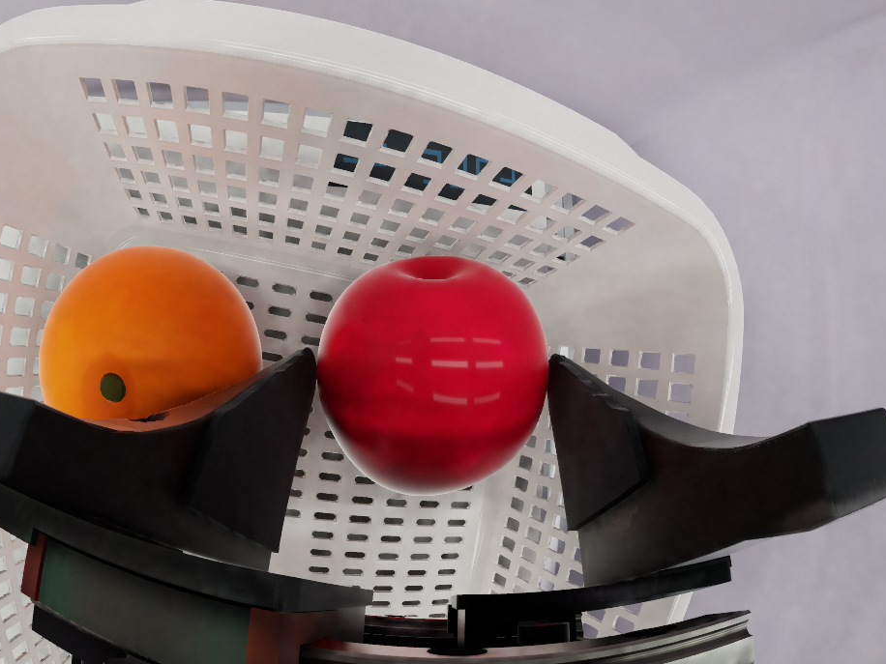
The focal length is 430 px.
Prompt: Grasp planning: width of the red apple at pixel (438, 387)?
Response: 6.9 centimetres

Prompt: how far apart the white plastic basket at pixel (9, 133) and the red apple at pixel (438, 387)
Response: 14.5 centimetres

